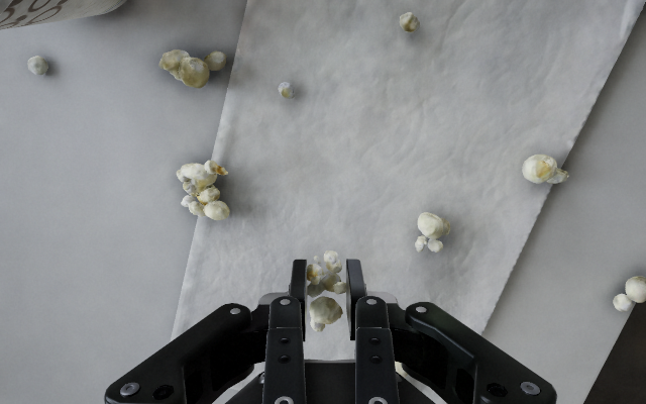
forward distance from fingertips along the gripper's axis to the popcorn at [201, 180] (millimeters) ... 25
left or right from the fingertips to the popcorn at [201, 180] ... left
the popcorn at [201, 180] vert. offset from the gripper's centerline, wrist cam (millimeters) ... 42 up
